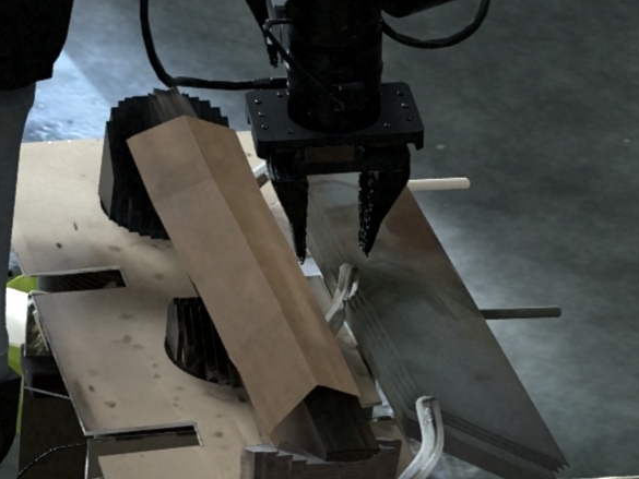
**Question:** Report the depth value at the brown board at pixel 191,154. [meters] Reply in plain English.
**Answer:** About 2.52 metres from the camera.

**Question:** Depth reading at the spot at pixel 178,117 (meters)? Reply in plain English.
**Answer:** The depth is 2.55 metres.

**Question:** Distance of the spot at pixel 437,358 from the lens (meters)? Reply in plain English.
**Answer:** The spot at pixel 437,358 sits about 2.40 metres away.

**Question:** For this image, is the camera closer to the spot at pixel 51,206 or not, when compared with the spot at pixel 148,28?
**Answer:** No

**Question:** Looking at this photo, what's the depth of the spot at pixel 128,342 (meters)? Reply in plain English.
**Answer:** Maybe 2.46 metres.

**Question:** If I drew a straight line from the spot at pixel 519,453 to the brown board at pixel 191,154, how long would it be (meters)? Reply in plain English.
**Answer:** Estimated: 0.35 metres.

